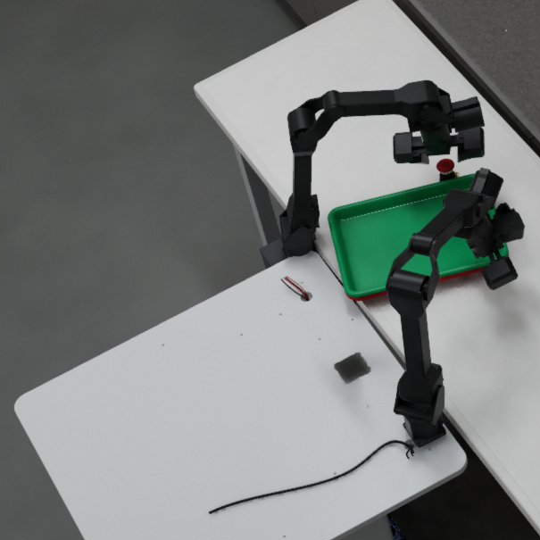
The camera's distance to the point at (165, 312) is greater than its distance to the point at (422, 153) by 1.08 meters.
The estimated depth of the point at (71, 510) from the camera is 4.06 meters.
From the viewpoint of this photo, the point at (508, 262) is 4.02 meters away.
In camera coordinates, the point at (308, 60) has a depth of 4.75 meters.
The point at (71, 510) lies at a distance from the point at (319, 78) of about 1.22 meters.
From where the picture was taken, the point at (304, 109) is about 4.14 meters away.
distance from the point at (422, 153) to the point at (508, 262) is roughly 0.35 meters
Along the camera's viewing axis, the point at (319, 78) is 4.70 meters out.
